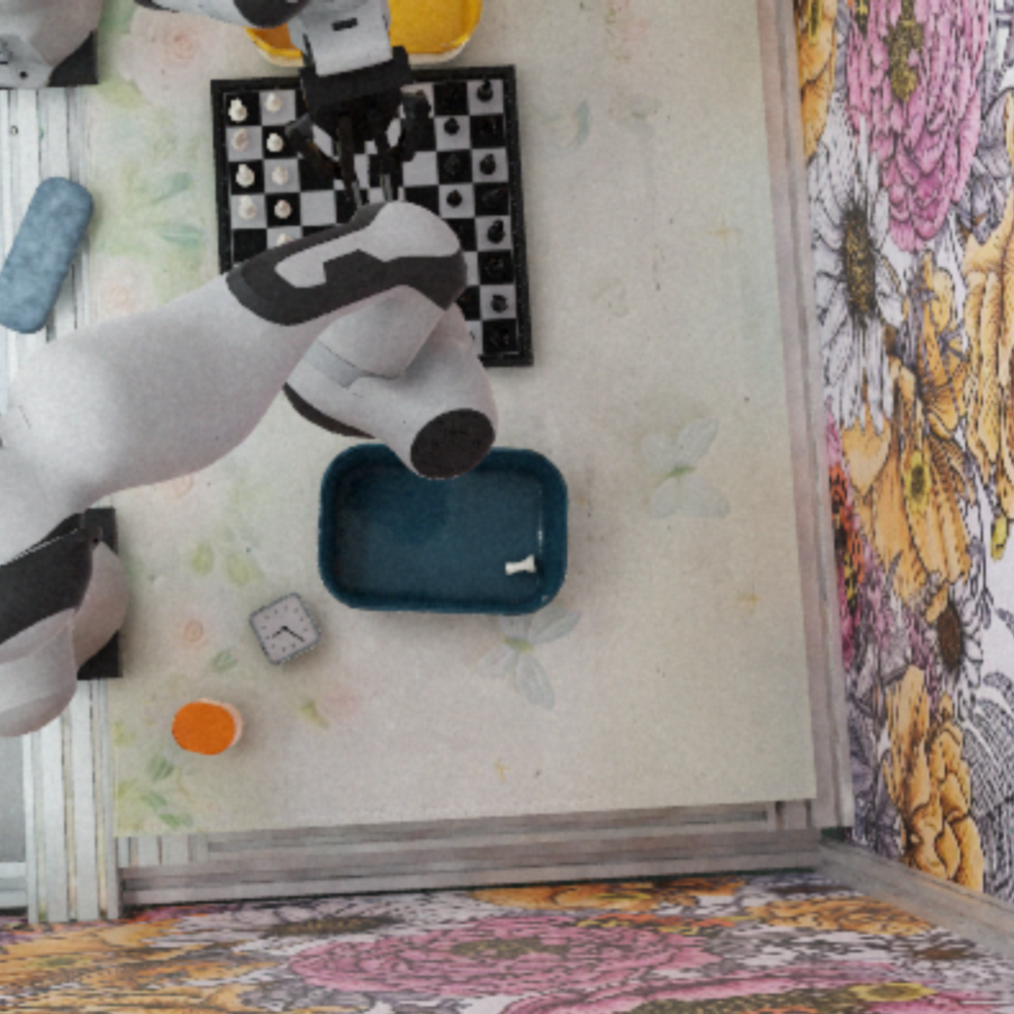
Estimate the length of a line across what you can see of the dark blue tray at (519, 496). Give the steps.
Real span ≈ 24.5 cm
Opposite edges: (318, 524), (566, 534)
Span in pixels = √((566 − 318)² + (534 − 524)²) = 248 px
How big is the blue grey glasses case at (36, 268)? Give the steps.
Real span ≈ 16.1 cm
Opposite edges: (10, 329), (73, 182)
Span in pixels = √((73 − 10)² + (329 − 182)²) = 160 px
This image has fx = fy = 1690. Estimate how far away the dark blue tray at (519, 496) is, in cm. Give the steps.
Depth = focal length × real span ÷ span in pixels = 1690 × 24.5 ÷ 248 = 167.0 cm
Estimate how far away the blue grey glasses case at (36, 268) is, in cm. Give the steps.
Depth = focal length × real span ÷ span in pixels = 1690 × 16.1 ÷ 160 = 170.1 cm
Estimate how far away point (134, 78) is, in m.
1.747
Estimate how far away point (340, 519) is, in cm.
170.7
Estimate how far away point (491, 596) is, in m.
1.703
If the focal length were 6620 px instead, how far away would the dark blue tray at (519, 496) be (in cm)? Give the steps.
Depth = focal length × real span ÷ span in pixels = 6620 × 24.5 ÷ 248 = 654.0 cm
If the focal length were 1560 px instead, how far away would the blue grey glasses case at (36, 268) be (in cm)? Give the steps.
Depth = focal length × real span ÷ span in pixels = 1560 × 16.1 ÷ 160 = 157.0 cm
